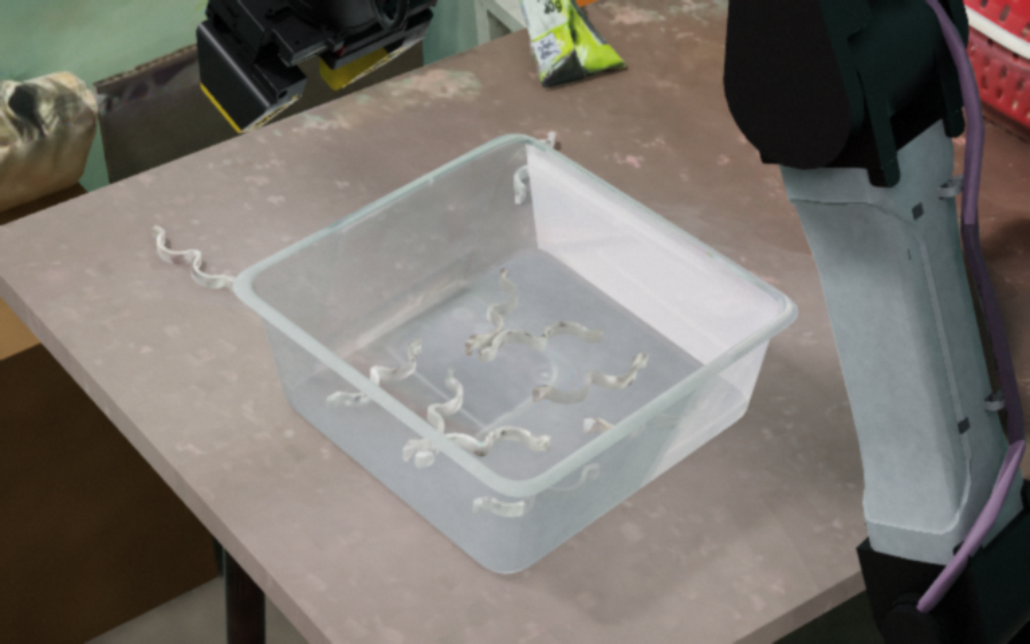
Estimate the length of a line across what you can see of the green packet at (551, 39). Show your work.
Physical size ~ 3.0 cm
Endpoints: (531, 44), (571, 35)
Size in pixels = sqrt((571 - 531)**2 + (44 - 35)**2) = 41 px
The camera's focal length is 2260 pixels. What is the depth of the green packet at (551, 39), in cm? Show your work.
Distance = focal length * physical size / size in pixels = 2260 * 3.0 / 41 = 165.4 cm
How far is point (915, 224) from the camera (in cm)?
94.8
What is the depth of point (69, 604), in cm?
202.4
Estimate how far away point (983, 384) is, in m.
0.999
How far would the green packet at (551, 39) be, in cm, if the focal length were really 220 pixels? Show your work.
Distance = focal length * physical size / size in pixels = 220 * 3.0 / 41 = 16.1 cm
